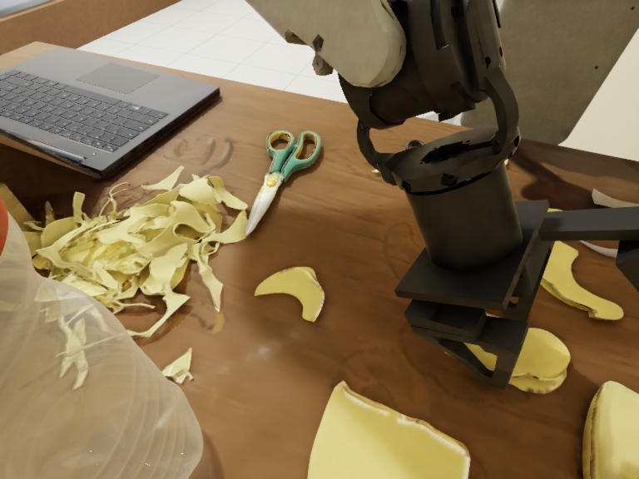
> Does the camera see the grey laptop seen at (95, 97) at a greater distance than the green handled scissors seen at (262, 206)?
yes
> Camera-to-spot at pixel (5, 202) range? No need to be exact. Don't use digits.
thirty-two centimetres
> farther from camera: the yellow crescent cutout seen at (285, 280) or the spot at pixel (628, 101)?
the spot at pixel (628, 101)
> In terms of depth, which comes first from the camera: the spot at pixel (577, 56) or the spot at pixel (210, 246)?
the spot at pixel (210, 246)
